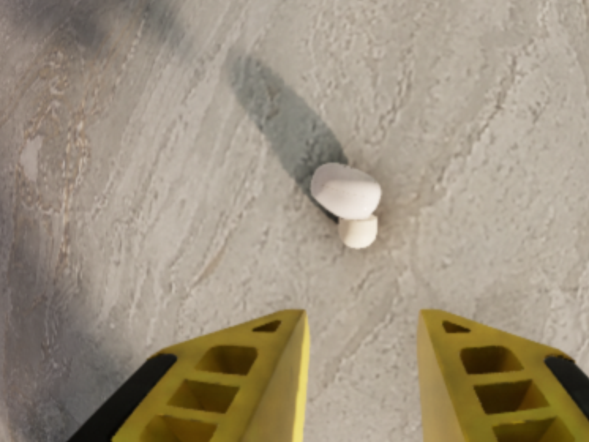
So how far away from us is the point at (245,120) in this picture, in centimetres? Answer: about 13.3 cm
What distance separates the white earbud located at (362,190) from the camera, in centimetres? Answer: about 10.9 cm
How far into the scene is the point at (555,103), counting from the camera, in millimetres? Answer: about 106 mm
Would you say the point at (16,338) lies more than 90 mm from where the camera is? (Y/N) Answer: Y
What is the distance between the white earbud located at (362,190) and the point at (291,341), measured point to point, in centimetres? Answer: about 5.0 cm
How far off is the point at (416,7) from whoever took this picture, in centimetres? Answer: about 11.6 cm
